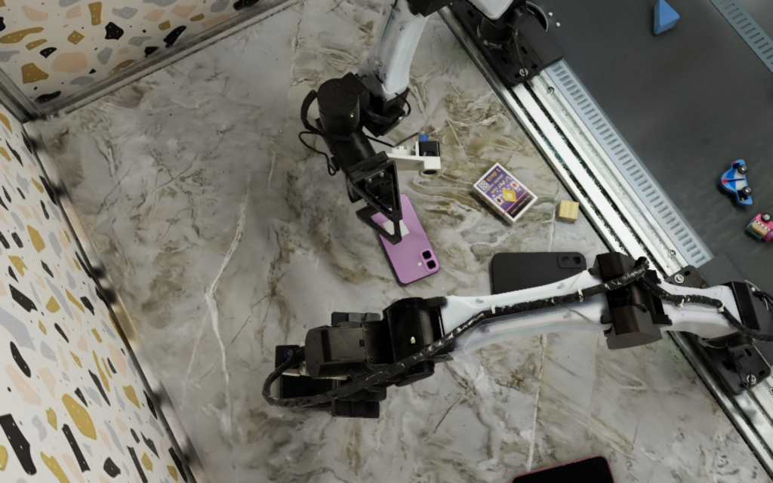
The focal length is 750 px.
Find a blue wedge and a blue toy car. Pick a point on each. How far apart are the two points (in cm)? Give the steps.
Blue wedge: at (665, 11), depth ≈ 133.4 cm
Blue toy car: at (735, 183), depth ≈ 124.4 cm
Gap in the image plane ≈ 32.1 cm
Depth gap = 133.4 - 124.4 = 9.0 cm
Straight-line distance = √(gap in the image plane² + depth gap²) = √(32.1² + 9.0²) = 33.3 cm
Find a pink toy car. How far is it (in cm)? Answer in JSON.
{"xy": [758, 226], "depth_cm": 121.1}
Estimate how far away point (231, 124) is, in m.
1.297
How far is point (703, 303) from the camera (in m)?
0.944
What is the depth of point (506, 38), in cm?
129.6
